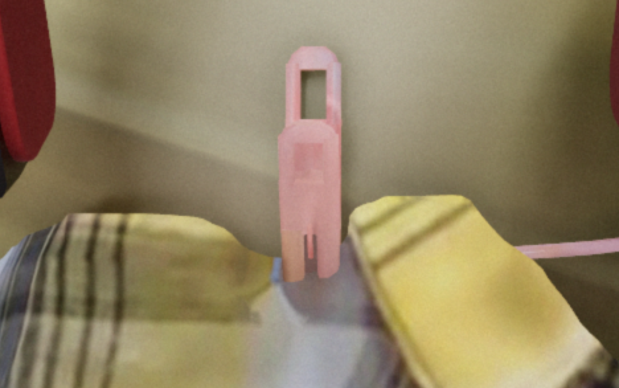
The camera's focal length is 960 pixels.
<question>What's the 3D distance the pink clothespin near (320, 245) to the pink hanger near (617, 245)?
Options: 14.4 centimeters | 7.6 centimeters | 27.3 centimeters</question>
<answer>7.6 centimeters</answer>
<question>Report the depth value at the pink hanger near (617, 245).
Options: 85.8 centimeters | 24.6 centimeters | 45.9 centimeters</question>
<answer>24.6 centimeters</answer>
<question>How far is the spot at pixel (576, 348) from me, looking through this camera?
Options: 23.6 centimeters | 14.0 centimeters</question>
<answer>23.6 centimeters</answer>
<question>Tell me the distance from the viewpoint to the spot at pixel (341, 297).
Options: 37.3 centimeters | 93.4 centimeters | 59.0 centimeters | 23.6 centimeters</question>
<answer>23.6 centimeters</answer>
